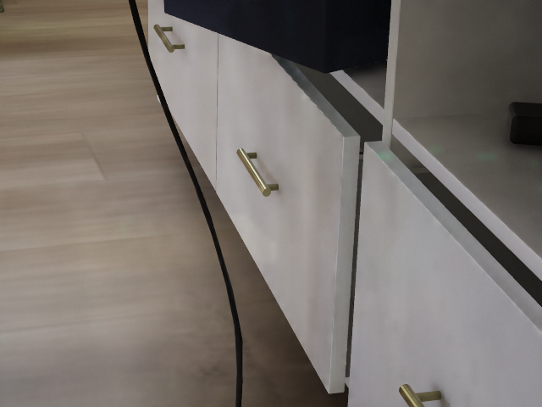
Q1. I want to know how far the surface at 502,309 is from the surface at 380,56.
[1] 0.6 m
[2] 0.2 m
[3] 0.3 m
[4] 0.4 m
A1. 4

Q2. Depth estimate for the surface at 168,158, please.
[1] 3.1 m
[2] 2.1 m
A2. 2

Q3. How far does the surface at 502,309 lie from the point of view of this shot?
[1] 0.5 m
[2] 0.3 m
[3] 0.2 m
[4] 0.8 m
A3. 4

